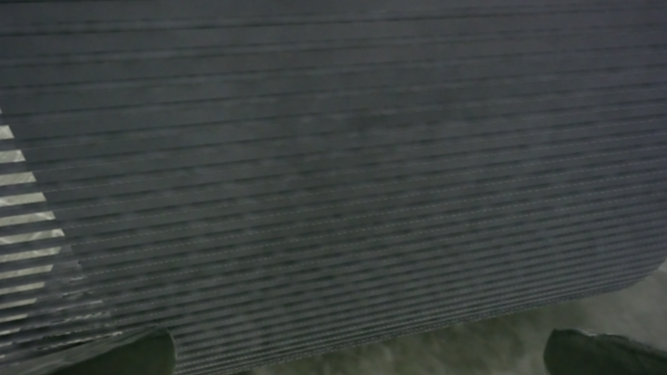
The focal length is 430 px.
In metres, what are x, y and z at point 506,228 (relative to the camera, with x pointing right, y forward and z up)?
(0.054, 0.132, -0.013)

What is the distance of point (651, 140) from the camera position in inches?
4.83

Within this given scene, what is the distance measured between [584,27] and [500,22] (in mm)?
22

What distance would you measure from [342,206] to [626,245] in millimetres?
113

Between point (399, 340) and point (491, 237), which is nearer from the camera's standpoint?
point (491, 237)

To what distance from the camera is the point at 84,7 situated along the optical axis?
79 mm

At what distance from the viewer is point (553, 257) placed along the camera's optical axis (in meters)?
0.150

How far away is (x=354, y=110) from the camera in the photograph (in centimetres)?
9.8

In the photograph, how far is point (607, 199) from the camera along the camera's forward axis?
0.134 m

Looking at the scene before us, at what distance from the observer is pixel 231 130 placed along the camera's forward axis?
96 mm

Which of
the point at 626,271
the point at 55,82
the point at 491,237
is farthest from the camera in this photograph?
the point at 626,271

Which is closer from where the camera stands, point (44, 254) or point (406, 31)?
point (406, 31)

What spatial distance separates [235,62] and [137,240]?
5.2cm

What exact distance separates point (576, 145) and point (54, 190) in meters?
0.131

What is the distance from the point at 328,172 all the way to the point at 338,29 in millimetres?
34

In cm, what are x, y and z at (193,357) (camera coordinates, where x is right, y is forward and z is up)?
(-4.7, 14.6, -5.7)

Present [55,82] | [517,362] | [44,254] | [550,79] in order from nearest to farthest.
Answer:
[55,82] → [550,79] → [517,362] → [44,254]

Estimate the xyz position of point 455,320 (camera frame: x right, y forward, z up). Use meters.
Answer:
(0.048, 0.170, -0.053)

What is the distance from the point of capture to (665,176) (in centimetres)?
13.3

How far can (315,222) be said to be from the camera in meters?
0.115

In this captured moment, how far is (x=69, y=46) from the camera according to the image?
8.1cm

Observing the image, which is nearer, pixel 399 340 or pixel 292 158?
pixel 292 158

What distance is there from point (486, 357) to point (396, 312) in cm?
7.9
